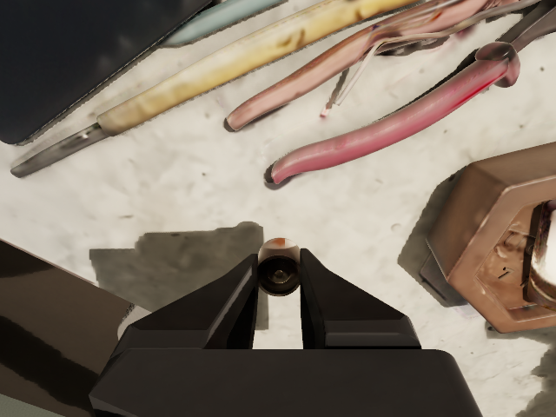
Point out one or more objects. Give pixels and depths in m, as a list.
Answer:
- small metallic cylinder [279, 276]: 0.151 m
- bent grey wire [492, 12]: 0.124 m
- long yellow rod [328, 19]: 0.152 m

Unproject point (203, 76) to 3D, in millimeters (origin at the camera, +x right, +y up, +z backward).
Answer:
(-33, 59, -165)

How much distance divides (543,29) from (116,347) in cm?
18.9

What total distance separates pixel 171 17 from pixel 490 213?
0.163 meters

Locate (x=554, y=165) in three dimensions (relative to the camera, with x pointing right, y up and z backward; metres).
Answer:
(0.126, 0.020, -0.160)

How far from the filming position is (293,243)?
0.154 m

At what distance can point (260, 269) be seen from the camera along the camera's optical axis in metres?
0.150

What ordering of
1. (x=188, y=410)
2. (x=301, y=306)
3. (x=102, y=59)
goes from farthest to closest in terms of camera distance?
1. (x=102, y=59)
2. (x=301, y=306)
3. (x=188, y=410)

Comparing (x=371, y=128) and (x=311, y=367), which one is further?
(x=371, y=128)

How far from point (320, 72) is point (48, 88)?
0.398 ft

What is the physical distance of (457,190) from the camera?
0.194m

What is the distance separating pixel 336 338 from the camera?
7.2 centimetres

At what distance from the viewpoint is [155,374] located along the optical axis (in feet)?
0.229

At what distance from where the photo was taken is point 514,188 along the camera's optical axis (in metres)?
0.155

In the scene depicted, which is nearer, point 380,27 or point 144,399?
point 144,399

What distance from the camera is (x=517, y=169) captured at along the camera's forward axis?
0.167 meters

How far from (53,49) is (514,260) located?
0.793ft

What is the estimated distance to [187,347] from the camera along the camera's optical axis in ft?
0.241
